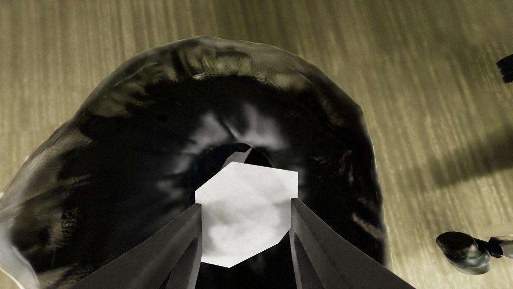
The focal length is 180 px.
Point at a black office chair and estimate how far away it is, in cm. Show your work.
Pixel: (457, 246)
Endpoints: (472, 274), (474, 237)
Apparent size = sqrt((474 - 472)**2 + (274 - 237)**2) = 37 px
Physical size ~ 6.3 cm
Distance from the camera = focal length * physical size / apparent size = 180 * 6.3 / 37 = 30.6 cm
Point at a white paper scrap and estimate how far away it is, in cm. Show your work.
Pixel: (233, 208)
Endpoints: (235, 264), (250, 164)
Apparent size = sqrt((250 - 235)**2 + (264 - 164)**2) = 101 px
Physical size ~ 4.4 cm
Distance from the camera = focal length * physical size / apparent size = 180 * 4.4 / 101 = 7.8 cm
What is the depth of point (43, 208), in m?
0.117
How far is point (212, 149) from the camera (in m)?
0.315
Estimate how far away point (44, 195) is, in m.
0.117
